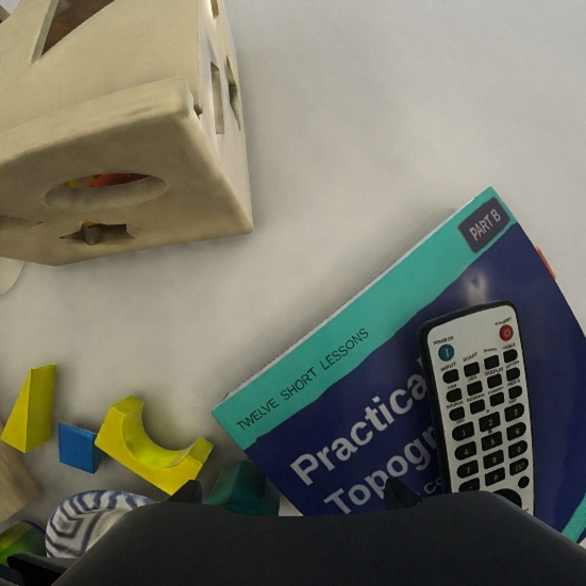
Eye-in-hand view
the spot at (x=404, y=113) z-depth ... 21 centimetres
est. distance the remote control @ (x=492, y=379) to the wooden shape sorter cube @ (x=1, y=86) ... 22 centimetres
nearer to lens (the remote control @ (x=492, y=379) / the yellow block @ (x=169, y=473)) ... the remote control
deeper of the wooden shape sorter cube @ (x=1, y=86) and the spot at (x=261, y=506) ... the spot at (x=261, y=506)
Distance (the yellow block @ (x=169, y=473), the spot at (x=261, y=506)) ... 6 centimetres
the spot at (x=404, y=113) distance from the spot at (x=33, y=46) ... 21 centimetres
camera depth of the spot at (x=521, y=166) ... 21 centimetres
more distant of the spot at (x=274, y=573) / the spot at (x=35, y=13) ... the spot at (x=35, y=13)
